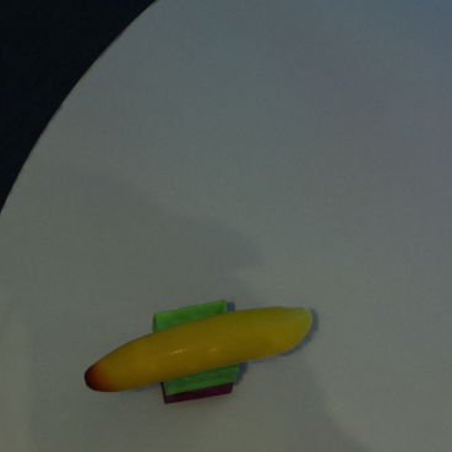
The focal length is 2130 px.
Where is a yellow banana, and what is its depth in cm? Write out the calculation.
Location: (181, 358)
Opposite edges: (84, 373), (312, 318)
Span in the image = √((312 - 84)² + (373 - 318)²) = 235 px
Physical span ≈ 17.3 cm
Distance = focal length × physical span / span in the image = 2130 × 17.3 / 235 = 156.8 cm
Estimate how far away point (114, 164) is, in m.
1.701
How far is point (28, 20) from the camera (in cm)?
247.4
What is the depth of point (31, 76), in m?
2.464
